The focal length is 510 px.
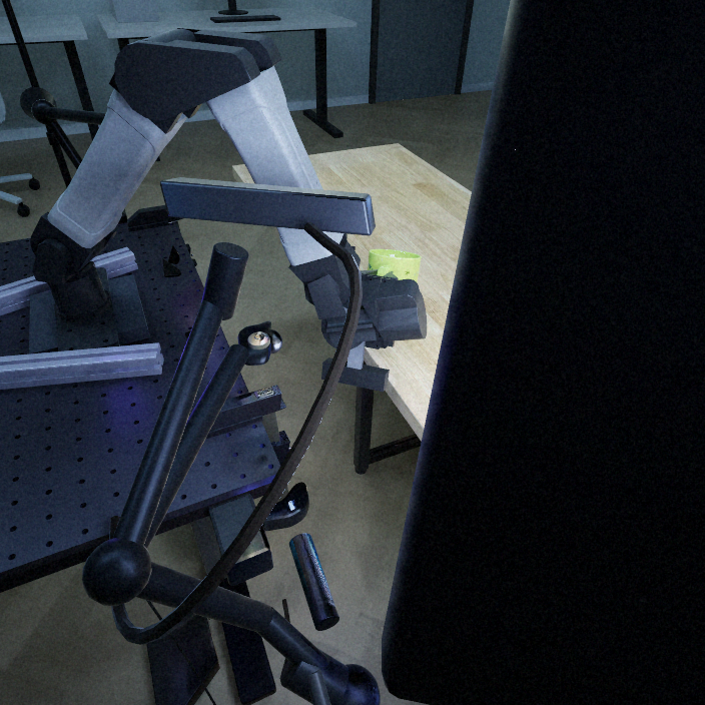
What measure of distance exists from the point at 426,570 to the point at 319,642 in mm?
1140

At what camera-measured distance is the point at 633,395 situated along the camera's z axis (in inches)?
5.38

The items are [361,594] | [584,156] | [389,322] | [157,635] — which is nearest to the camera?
[584,156]

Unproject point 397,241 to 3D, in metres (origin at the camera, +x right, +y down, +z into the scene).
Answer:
(0.094, -0.233, 1.064)

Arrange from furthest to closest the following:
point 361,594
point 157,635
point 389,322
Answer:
point 361,594 → point 389,322 → point 157,635

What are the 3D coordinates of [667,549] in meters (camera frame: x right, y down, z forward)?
(0.088, 0.055, 0.142)

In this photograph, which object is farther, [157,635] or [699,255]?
[157,635]

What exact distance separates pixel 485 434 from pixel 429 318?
2.397 ft

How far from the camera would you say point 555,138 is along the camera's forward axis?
5.06 inches

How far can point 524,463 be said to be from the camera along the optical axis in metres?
0.14

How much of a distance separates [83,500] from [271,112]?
414 millimetres

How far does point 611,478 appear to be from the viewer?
140 millimetres

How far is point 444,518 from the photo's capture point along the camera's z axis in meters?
0.14

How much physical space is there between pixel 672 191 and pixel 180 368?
1.089 feet

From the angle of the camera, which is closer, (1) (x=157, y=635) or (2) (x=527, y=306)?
(2) (x=527, y=306)

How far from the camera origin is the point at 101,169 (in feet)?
1.74

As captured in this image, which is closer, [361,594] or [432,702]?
[432,702]

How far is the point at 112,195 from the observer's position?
549 millimetres

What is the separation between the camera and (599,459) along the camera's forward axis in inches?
5.50

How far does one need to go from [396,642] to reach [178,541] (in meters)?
1.29

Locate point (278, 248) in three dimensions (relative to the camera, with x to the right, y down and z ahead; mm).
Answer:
(-353, -501, 2441)

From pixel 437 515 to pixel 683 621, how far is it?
7.6 centimetres

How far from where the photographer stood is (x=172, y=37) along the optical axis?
0.45m
